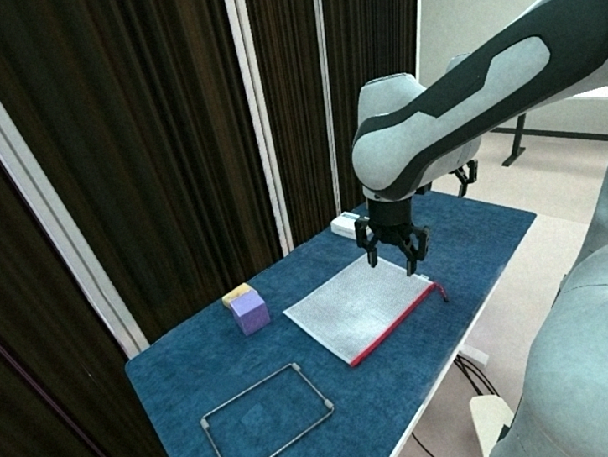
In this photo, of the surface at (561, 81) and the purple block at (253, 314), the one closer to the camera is the surface at (561, 81).
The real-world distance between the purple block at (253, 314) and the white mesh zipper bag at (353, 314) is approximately 25.4 cm.
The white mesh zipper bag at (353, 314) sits 78.3 cm from the camera.
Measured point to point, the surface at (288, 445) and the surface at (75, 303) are 60.4 cm apart.
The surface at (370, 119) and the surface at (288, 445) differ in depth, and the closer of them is the surface at (370, 119).
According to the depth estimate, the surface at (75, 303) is 79.1 cm from the camera.
